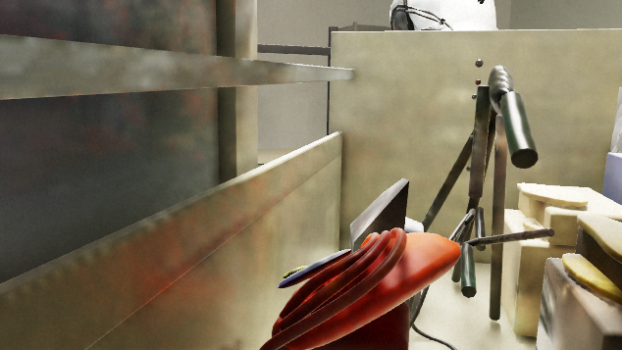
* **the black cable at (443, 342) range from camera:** 39.2 cm
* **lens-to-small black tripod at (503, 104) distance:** 35.2 cm
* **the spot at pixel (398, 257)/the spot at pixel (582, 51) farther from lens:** the spot at pixel (582, 51)
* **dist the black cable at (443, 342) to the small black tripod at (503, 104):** 20.1 cm
